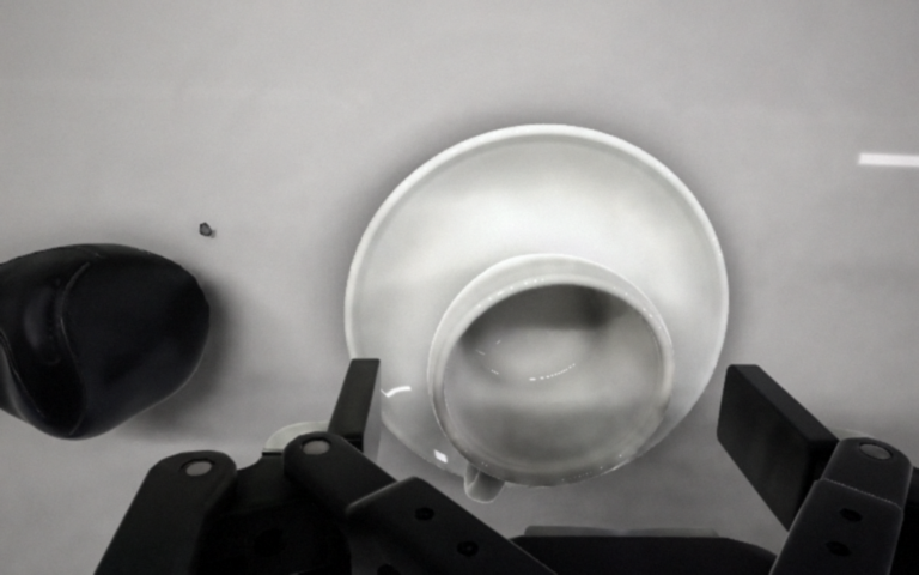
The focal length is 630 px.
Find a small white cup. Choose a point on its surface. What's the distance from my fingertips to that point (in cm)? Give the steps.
Where the fingertips would meet: pixel (544, 374), depth ≈ 17.2 cm
Small white cup: pixel (561, 352), depth ≈ 20.9 cm
Ahead = object depth − fingertip depth = 20.9 − 17.2 = 3.7 cm
Right of the fingertips ≈ 1.1 cm
Down from the fingertips ≈ -0.2 cm
Distance = √(ahead² + right² + down²) = √(3.7² + 1.1² + (-0.2)²) = 3.9 cm
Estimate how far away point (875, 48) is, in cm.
19.3
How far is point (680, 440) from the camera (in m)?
0.235
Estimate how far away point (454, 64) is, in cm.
19.1
